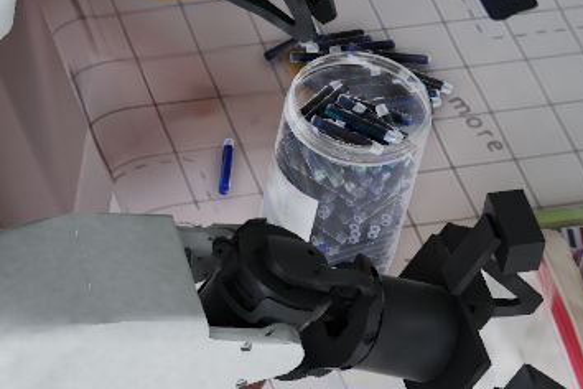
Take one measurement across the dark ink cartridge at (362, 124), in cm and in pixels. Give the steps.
Real span ≈ 5.1 cm
Edge pixels: (326, 108), (396, 139)
Span in pixels = √((396 - 326)² + (139 - 108)²) = 77 px
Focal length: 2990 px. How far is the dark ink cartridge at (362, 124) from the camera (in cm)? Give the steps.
Depth = focal length × real span / span in pixels = 2990 × 5.1 / 77 = 198.0 cm
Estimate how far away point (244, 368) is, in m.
1.650
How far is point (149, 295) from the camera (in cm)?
162.0
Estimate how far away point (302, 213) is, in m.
1.989
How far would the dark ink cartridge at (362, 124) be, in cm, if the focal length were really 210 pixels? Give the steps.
Depth = focal length × real span / span in pixels = 210 × 5.1 / 77 = 13.9 cm
